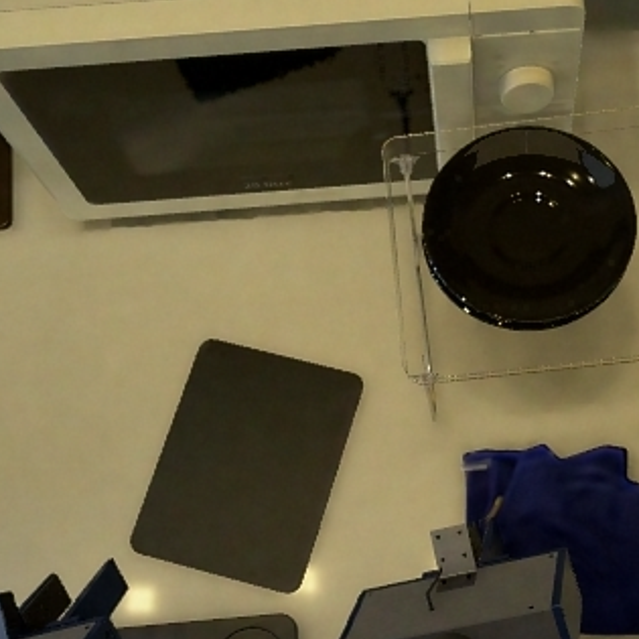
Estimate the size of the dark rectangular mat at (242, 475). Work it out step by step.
True size ≈ 19.8 cm
Opposite edges: (212, 573), (280, 355)
Size in the image = √((280 − 212)² + (573 − 355)²) = 228 px
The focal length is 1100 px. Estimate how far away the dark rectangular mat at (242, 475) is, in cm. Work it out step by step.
Distance = focal length × true size ÷ size in the image = 1100 × 19.8 ÷ 228 = 95.5 cm
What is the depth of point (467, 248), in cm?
81.8
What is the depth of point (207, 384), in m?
0.951
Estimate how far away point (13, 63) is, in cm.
76.4
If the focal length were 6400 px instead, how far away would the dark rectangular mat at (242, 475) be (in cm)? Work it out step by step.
Distance = focal length × true size ÷ size in the image = 6400 × 19.8 ÷ 228 = 555.8 cm
